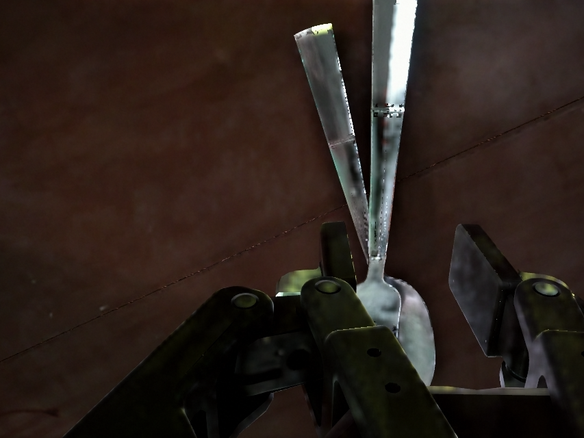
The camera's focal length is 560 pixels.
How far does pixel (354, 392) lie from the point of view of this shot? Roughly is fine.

approx. 9 cm

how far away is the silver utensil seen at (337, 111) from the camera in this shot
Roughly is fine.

approx. 22 cm

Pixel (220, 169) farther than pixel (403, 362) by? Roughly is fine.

approx. 14 cm

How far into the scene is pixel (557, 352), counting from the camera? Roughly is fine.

approx. 10 cm

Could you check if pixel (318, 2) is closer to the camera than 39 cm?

yes

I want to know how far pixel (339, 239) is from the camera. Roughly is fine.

approx. 15 cm

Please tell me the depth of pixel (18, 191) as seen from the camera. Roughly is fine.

approx. 24 cm

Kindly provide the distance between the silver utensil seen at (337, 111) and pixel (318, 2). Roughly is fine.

approx. 4 cm

